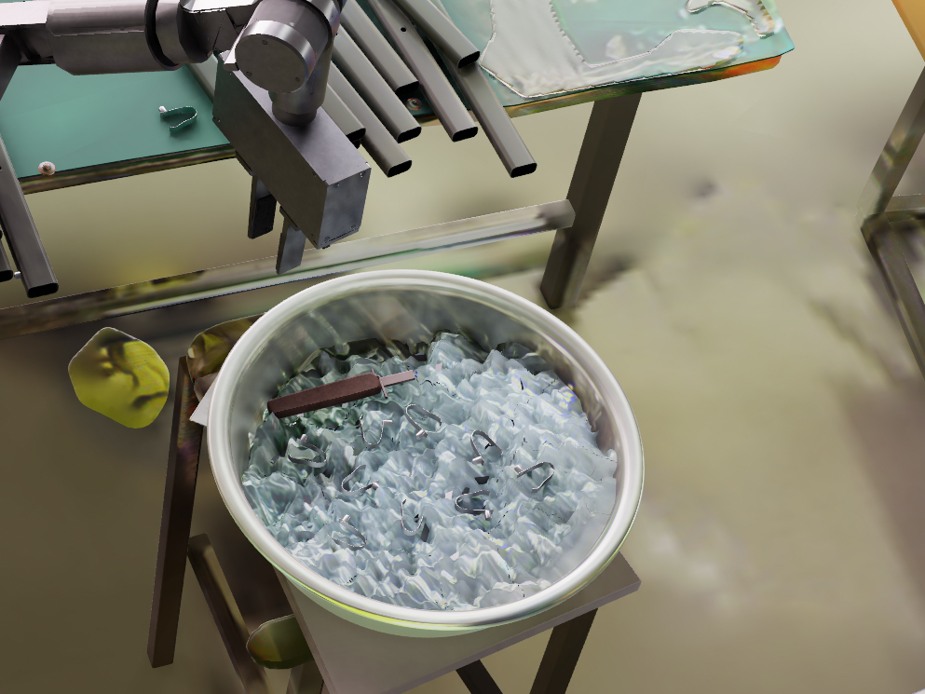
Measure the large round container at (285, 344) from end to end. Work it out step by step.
Actual size ≈ 38.4 cm
Endpoints: (222, 499), (628, 400)
Size in the image = √((628 − 222)² + (499 − 400)²) = 418 px
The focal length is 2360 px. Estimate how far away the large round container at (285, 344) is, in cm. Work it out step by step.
Depth = focal length × actual size ÷ size in the image = 2360 × 38.4 ÷ 418 = 216.8 cm
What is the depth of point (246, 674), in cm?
242.0
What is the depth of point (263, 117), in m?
1.95
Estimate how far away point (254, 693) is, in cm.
240.8
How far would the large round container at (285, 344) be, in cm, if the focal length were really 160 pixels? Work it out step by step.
Depth = focal length × actual size ÷ size in the image = 160 × 38.4 ÷ 418 = 14.7 cm
